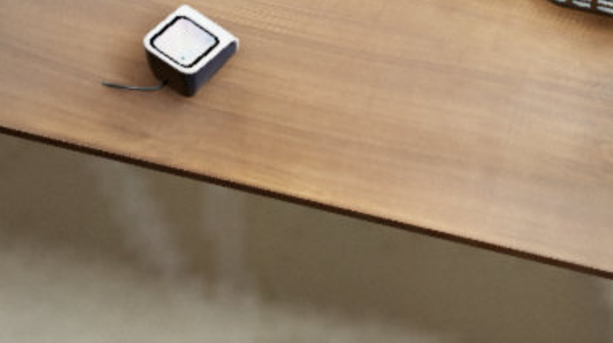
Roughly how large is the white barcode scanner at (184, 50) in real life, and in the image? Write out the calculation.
Actual size ≈ 10.9 cm
Opposite edges: (157, 78), (213, 22)
Apparent size = sqrt((213 - 157)^2 + (78 - 22)^2) = 79 px
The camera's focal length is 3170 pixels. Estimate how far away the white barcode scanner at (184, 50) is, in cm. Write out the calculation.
Depth = focal length * actual size / apparent size = 3170 * 10.9 / 79 = 437.4 cm
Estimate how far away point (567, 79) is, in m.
4.363
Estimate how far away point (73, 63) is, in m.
4.374
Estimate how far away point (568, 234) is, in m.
4.258
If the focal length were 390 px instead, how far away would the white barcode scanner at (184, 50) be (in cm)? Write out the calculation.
Depth = focal length * actual size / apparent size = 390 * 10.9 / 79 = 53.8 cm
